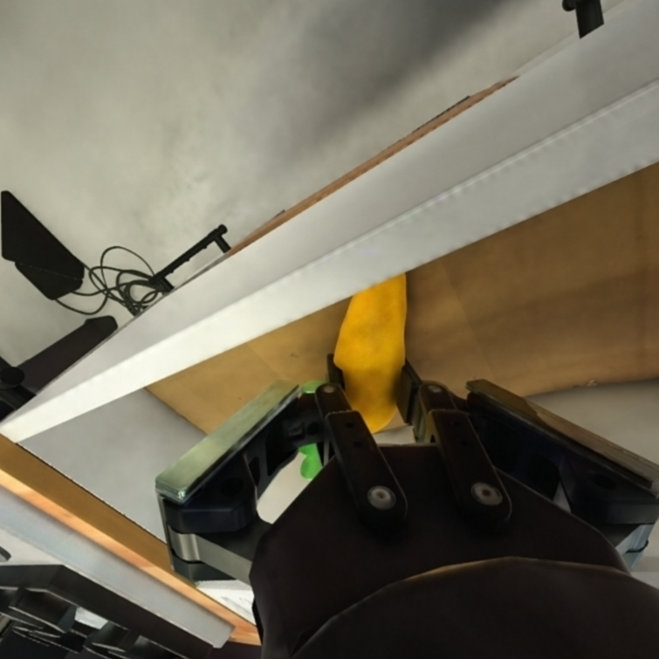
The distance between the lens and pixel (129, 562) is 20 centimeters.
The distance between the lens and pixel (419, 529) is 7 centimeters.
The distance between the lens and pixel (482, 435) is 12 centimeters.
